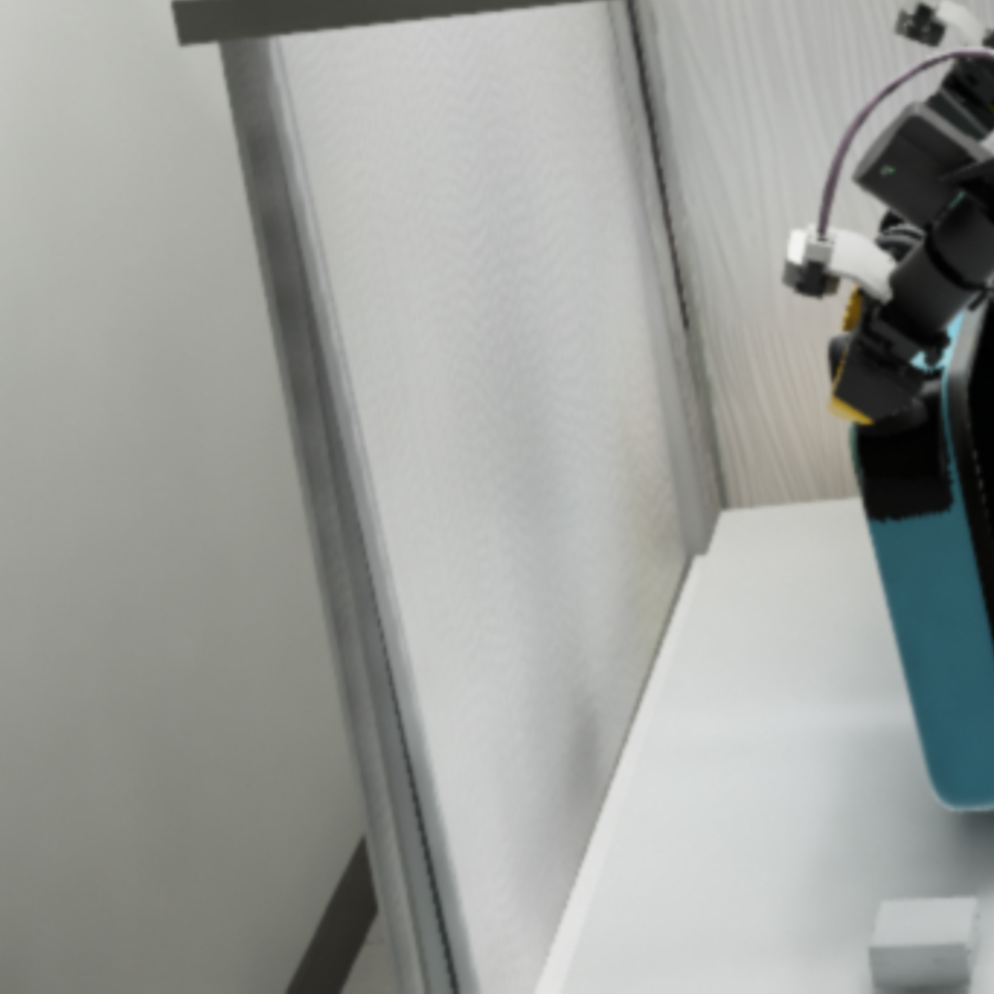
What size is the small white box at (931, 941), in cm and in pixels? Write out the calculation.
Physical size: about 8.6 cm
Endpoints: (869, 944), (982, 940)
Size in pixels = sqrt((982 - 869)^2 + (944 - 940)^2) = 113 px
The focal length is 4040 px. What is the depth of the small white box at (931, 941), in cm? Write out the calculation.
Depth = focal length * physical size / size in pixels = 4040 * 8.6 / 113 = 307.5 cm
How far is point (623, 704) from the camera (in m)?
3.585
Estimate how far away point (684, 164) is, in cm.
383.6
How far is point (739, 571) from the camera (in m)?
3.715
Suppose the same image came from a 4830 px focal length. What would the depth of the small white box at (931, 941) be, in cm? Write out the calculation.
Depth = focal length * physical size / size in pixels = 4830 * 8.6 / 113 = 367.6 cm
